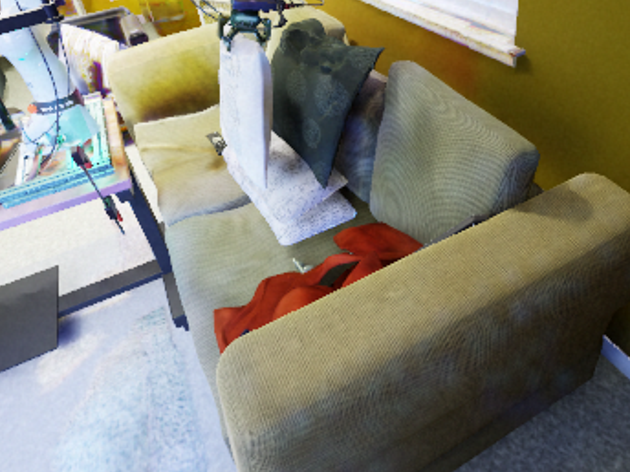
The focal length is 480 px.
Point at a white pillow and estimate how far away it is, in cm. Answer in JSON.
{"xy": [244, 79], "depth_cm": 124.8}
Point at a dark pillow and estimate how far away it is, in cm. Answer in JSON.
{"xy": [306, 101], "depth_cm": 143.4}
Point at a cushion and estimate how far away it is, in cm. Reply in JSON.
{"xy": [423, 167], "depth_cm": 121.3}
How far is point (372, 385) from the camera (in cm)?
78.6
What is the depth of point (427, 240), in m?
1.258
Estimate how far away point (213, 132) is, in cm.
208.4
